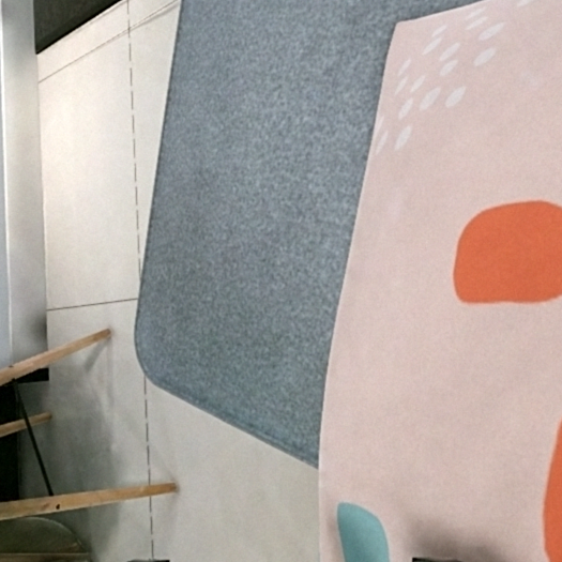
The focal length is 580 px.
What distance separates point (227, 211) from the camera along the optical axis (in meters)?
0.56

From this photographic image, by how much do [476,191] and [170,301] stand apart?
0.43 metres

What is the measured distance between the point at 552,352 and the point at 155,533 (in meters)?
1.19

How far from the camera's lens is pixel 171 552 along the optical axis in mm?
1172

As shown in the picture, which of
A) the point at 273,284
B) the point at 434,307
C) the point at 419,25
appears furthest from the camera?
the point at 273,284

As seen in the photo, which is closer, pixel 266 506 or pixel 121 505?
pixel 266 506

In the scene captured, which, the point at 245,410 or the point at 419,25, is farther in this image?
the point at 245,410

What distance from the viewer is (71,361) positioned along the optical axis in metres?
1.42

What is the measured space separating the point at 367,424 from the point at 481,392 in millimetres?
64

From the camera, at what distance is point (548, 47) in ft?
0.83

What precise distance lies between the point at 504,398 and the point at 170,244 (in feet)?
1.55

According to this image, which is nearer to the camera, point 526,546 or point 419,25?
point 526,546

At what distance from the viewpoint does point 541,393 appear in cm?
18.1

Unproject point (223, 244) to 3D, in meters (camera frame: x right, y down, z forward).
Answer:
(-0.056, -0.035, 0.566)

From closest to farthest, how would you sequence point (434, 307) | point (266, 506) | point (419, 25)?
point (434, 307) → point (419, 25) → point (266, 506)

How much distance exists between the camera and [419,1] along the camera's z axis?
1.457 ft

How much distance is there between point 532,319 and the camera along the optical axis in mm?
192

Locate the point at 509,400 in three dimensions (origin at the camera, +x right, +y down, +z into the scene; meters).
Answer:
(0.074, 0.039, 0.190)

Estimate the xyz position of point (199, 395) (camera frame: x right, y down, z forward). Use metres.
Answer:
(-0.083, 0.117, 0.594)

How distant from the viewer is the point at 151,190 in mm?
1241

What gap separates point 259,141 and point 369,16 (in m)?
0.14

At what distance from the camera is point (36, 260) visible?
4.873ft

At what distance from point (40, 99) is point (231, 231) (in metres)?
1.22
